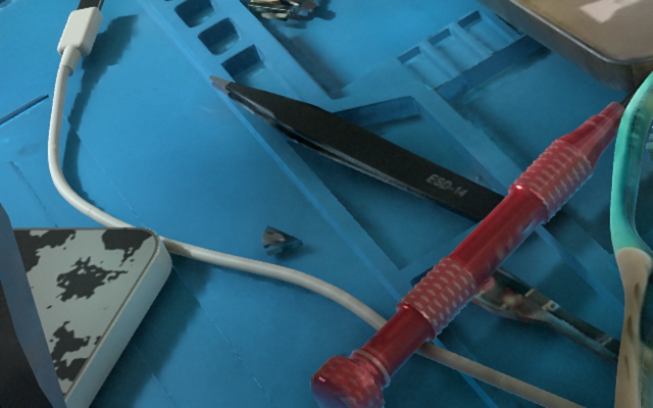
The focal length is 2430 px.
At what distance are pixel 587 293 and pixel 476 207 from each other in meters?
0.041

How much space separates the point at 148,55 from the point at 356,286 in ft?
0.445

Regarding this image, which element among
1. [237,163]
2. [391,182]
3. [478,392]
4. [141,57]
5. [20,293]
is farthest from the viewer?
[141,57]

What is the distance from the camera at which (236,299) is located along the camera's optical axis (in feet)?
1.815

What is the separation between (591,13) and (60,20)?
176mm

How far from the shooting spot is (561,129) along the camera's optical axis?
1.828 ft

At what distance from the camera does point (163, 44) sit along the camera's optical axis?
2.138 ft

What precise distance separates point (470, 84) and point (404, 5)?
0.048 meters

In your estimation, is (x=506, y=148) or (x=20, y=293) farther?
(x=506, y=148)

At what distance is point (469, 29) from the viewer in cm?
59.7

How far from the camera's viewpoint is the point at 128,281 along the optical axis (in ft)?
1.836

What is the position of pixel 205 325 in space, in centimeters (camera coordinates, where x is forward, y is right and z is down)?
(55.1, -2.7, 2.8)

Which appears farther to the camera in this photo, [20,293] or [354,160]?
[354,160]

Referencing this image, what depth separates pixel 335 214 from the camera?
556mm

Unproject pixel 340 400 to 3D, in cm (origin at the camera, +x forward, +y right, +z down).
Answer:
(49.0, 0.3, 4.0)

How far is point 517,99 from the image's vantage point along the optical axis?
1.878ft

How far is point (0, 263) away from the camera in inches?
14.73
